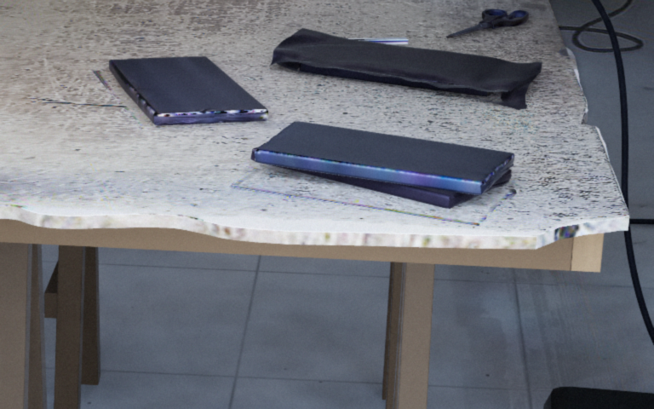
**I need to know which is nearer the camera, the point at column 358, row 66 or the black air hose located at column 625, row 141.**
the point at column 358, row 66

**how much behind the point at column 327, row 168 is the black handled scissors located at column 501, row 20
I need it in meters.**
0.92 meters

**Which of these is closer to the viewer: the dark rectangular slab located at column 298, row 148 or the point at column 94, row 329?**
the dark rectangular slab located at column 298, row 148

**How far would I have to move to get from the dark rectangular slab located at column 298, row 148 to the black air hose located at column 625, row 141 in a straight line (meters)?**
1.46 meters

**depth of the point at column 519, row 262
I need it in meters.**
2.74 meters

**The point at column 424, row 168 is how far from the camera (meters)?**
2.68 meters

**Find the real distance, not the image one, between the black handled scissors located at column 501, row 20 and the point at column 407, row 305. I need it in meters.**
0.71 meters

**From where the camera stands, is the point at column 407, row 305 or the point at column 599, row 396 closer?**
the point at column 407, row 305

